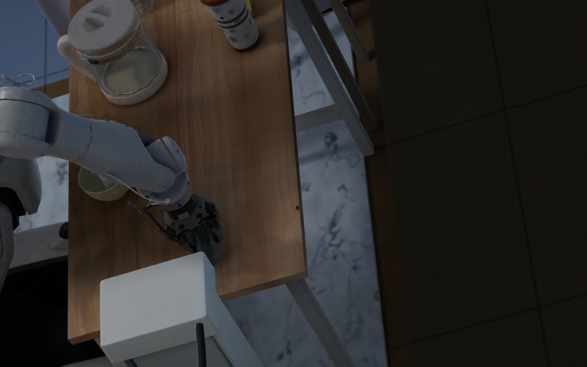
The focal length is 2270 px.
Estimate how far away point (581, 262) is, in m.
5.01
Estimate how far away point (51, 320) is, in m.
5.05
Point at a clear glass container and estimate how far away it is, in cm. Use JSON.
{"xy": [137, 61], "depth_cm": 466.0}
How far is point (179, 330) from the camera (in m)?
3.93
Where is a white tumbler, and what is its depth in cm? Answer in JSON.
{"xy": [231, 21], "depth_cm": 463.5}
